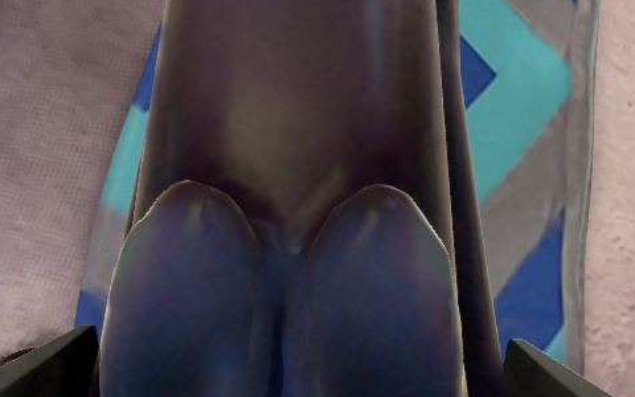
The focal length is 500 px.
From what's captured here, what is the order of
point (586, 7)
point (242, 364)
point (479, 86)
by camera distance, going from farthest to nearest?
1. point (586, 7)
2. point (479, 86)
3. point (242, 364)

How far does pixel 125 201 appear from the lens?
0.27 metres

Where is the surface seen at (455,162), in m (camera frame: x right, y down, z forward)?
(0.031, -0.009, 0.114)

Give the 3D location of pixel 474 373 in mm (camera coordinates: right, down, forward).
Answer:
(28, 31, 93)

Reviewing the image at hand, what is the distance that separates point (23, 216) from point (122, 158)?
0.06 m

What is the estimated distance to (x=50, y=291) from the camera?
0.27 metres

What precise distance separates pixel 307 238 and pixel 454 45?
0.11m

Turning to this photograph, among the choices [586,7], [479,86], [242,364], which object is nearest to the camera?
[242,364]

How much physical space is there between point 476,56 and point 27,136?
274mm

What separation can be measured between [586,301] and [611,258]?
3.3 centimetres

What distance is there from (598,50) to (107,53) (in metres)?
0.33

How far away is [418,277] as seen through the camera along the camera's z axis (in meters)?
0.04

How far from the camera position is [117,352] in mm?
35

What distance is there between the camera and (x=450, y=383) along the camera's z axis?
0.04m

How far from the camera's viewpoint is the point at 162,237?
0.04 metres

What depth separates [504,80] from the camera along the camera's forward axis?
1.039ft

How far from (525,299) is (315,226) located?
0.29m

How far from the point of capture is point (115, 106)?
11.18 inches

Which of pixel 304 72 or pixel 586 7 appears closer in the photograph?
pixel 304 72

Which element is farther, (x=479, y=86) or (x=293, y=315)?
(x=479, y=86)

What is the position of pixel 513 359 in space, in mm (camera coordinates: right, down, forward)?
(41, 33, 108)

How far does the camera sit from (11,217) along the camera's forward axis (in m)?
0.27
